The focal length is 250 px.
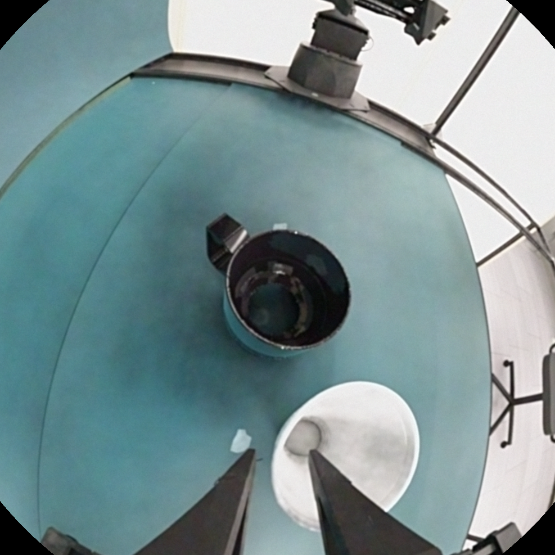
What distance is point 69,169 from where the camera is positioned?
208mm

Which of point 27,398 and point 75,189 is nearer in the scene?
point 27,398

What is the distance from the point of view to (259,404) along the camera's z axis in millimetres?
162

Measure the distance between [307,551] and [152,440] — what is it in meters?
0.157

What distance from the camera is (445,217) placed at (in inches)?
13.03

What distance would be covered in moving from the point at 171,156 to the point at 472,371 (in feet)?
1.447

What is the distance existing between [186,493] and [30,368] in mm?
161

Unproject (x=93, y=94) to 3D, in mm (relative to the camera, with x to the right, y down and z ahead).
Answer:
(-322, -317, 258)

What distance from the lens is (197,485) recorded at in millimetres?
124

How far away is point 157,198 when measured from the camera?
217mm

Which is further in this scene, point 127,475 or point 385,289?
point 385,289

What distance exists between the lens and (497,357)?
1.181 metres

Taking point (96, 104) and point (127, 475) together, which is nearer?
point (127, 475)

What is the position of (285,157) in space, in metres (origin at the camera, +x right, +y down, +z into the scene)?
(0.010, -0.151, 0.286)

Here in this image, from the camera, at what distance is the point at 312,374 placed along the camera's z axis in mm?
180

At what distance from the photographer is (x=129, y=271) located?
180 mm

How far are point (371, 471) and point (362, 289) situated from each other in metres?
0.160
